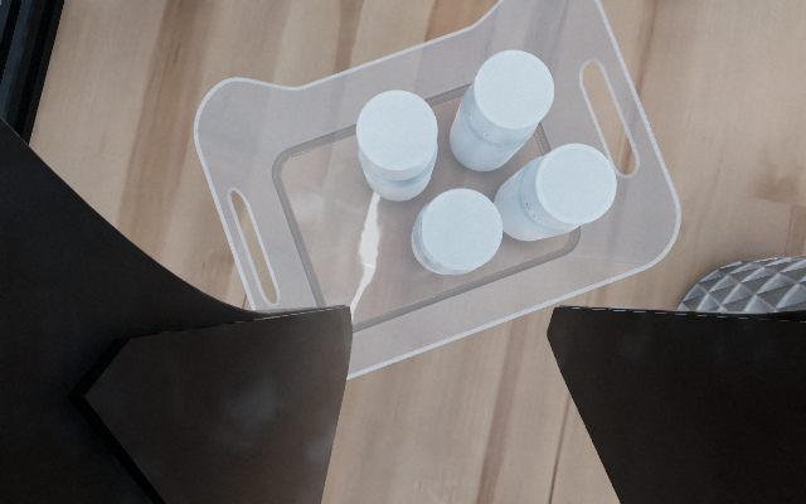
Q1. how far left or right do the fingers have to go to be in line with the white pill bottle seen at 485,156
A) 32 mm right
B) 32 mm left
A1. A

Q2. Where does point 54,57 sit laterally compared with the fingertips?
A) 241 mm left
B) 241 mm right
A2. A

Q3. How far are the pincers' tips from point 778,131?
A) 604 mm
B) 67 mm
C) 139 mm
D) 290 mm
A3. D

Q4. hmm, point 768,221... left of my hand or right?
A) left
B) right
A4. B

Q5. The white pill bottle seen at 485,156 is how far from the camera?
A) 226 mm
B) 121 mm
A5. A

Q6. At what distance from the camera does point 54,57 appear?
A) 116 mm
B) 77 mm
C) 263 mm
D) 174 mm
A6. C

